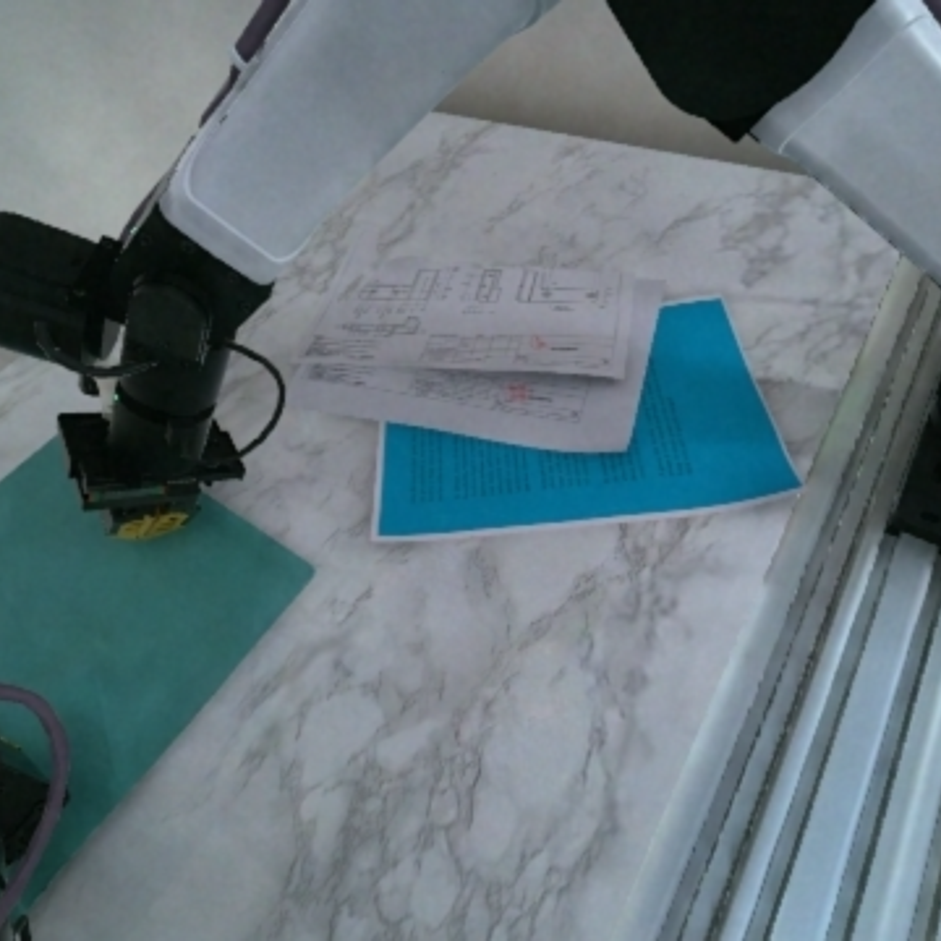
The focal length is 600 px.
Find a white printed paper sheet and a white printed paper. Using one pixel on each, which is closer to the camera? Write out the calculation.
White printed paper sheet: at (401, 330), depth ~ 55.4 cm
White printed paper: at (492, 414), depth ~ 48.0 cm
Comparison: 48.0 < 55.4
Answer: white printed paper
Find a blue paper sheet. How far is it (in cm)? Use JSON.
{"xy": [699, 456], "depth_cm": 43.2}
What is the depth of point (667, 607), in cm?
37.6
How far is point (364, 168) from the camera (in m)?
0.241
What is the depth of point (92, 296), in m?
0.300
